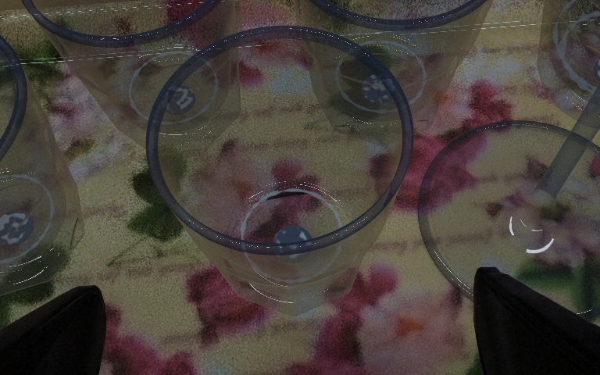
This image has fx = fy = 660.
[request] Camera-to-clear drinking glass located at [308, 110] range? Answer in centimeters. Digits only.
[reply] 19
[request] Could you check if point [172, 298] is closer to the camera than 10 cm? (Y/N)
[reply] N.
[request] What depth does the camera see point [466, 122] at? Answer in centimeters. Digits only.
[reply] 24
[request] From where this photo was taken, how far away is point [548, 119]? Answer in centimeters. Digits only.
[reply] 24
[request] Depth check: which is nearer the camera, point [376, 262] or point [18, 336]?
[reply] point [18, 336]
[request] Going by depth from the camera, is point [205, 264] the nearer one relative to point [94, 327]? (Y/N)
[reply] N.
